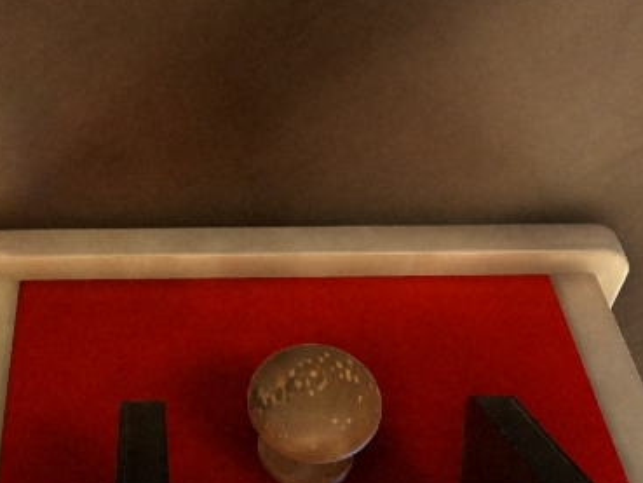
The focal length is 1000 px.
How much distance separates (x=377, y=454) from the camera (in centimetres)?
18.8

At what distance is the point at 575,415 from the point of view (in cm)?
20.0

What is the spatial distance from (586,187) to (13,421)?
0.128 m

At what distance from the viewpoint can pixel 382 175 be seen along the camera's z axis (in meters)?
0.214

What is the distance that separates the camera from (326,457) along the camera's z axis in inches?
6.60

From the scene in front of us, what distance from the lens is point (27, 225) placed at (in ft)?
0.690

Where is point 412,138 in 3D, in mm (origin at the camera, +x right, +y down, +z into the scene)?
(17, -20, 208)

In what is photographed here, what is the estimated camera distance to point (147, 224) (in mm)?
215

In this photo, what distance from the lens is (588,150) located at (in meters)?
0.217

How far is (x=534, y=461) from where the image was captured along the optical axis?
145 mm

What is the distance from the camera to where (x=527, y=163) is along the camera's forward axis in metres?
0.217

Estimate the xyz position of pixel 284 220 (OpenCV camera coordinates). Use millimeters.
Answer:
(-8, -4, 219)

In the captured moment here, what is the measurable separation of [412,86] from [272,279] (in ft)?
0.162

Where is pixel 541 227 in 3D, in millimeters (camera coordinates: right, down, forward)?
(45, -3, 227)

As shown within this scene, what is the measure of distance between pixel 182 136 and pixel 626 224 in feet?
0.327
